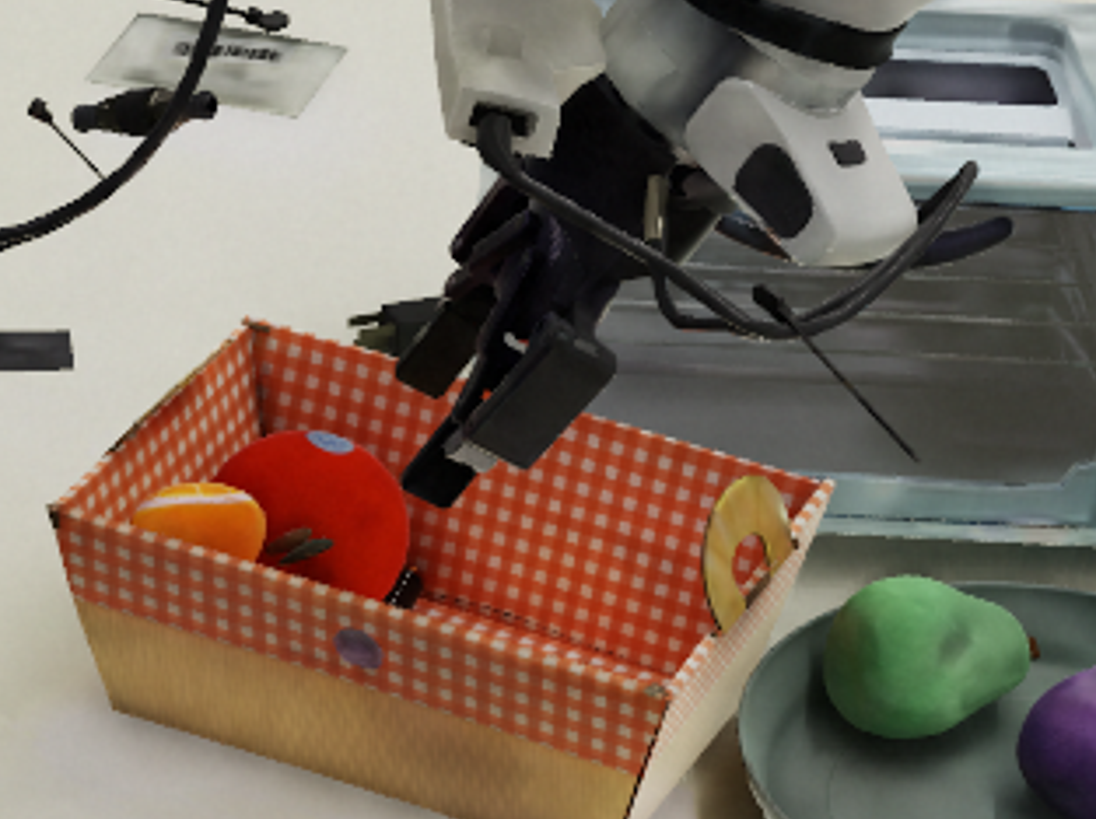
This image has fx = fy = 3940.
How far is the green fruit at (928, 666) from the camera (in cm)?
158.5
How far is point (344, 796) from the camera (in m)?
1.551
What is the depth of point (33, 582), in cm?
167.5
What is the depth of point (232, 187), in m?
2.015
